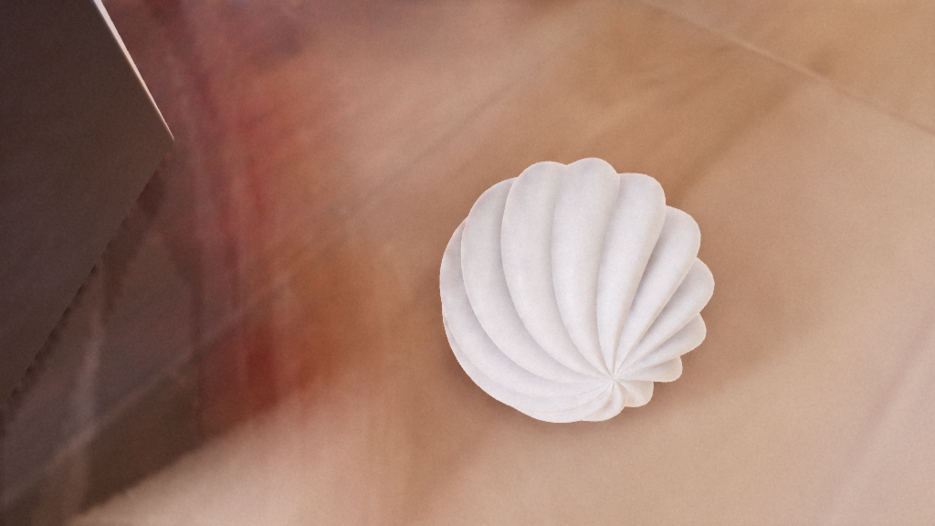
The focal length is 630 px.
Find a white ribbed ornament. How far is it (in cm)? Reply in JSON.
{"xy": [570, 278], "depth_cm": 12.0}
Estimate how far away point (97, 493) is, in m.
0.158
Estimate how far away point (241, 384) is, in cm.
17.3
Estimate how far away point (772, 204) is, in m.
0.202
